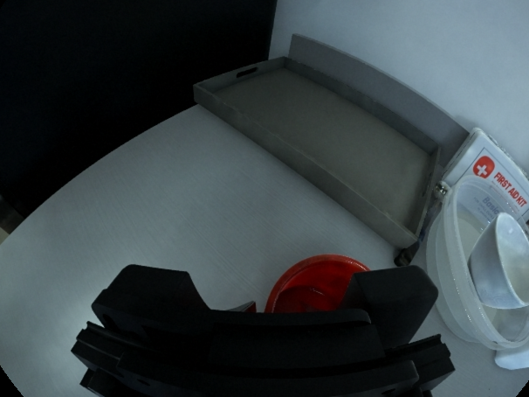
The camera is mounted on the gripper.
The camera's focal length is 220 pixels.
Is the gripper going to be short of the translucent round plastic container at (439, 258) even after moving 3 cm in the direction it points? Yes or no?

yes

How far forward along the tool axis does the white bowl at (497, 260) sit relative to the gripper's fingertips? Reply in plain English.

In the pointing direction, the distance still to close between the jaws and the white bowl at (497, 260) is 0.9 cm.

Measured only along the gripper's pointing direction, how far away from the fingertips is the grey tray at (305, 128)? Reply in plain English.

Moving straight along its axis, the tool tip reaches the level of the grey tray at (305, 128) after 26.2 cm.

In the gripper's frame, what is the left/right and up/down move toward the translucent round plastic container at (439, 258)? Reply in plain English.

The sideways and vertical offset from the gripper's axis to the translucent round plastic container at (439, 258) is 19.3 cm to the right and 1.9 cm down.

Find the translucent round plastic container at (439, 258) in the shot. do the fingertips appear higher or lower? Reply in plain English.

In the shot, the fingertips appear lower than the translucent round plastic container at (439, 258).

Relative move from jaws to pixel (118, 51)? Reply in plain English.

Getting the fingertips onto pixel (118, 51) requires moving 24.7 cm to the left, 24.2 cm up and 18.6 cm forward.

